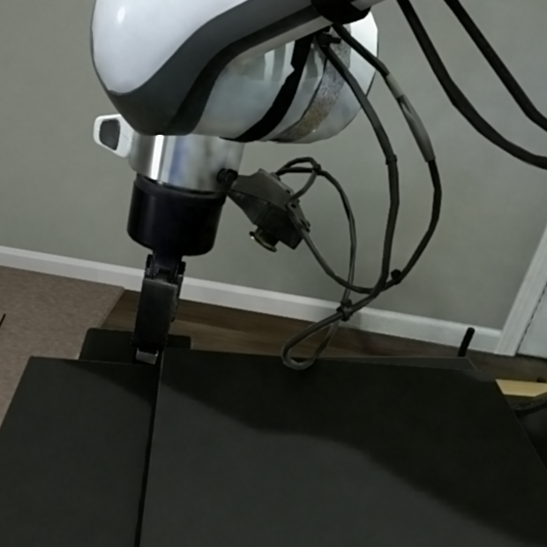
In the real scene, the surface at (424, 446) and the surface at (269, 542) are separated by 14 cm, point to point.
Relative to the camera, the surface at (424, 446) sits at a depth of 42 cm.
The range from the camera to the surface at (83, 290) is 214 cm.
The estimated depth of the surface at (471, 480) from the camera is 40 cm.
Given the surface at (467, 493) and the surface at (472, 122), the farther one from the lens is the surface at (467, 493).
From where the picture was taken, the surface at (269, 542) is about 33 cm away.
In this image, the depth of the surface at (181, 520) is roughly 34 cm.
